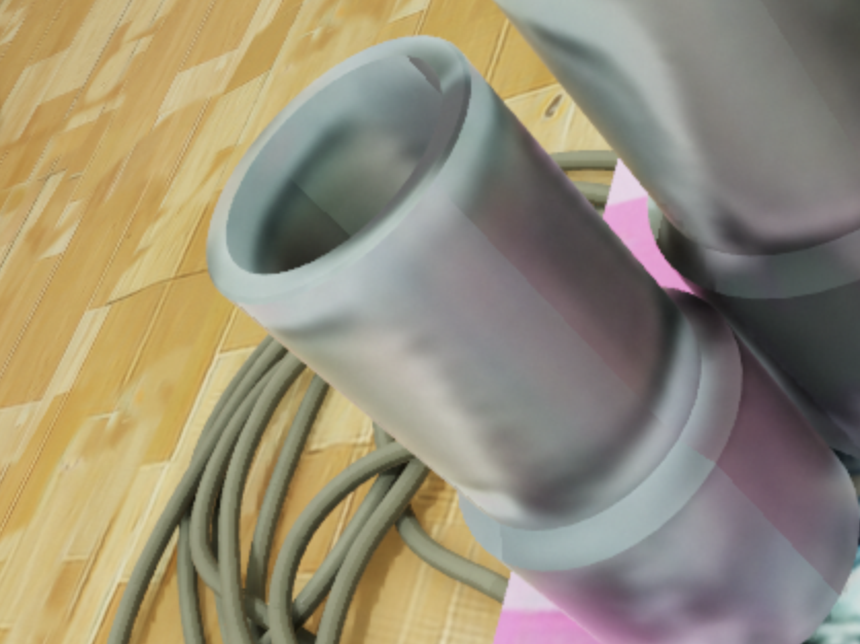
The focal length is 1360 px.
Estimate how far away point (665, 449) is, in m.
0.163
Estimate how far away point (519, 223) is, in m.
0.142
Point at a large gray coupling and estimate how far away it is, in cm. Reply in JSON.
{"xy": [599, 463], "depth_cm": 16.0}
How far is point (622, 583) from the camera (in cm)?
17.0
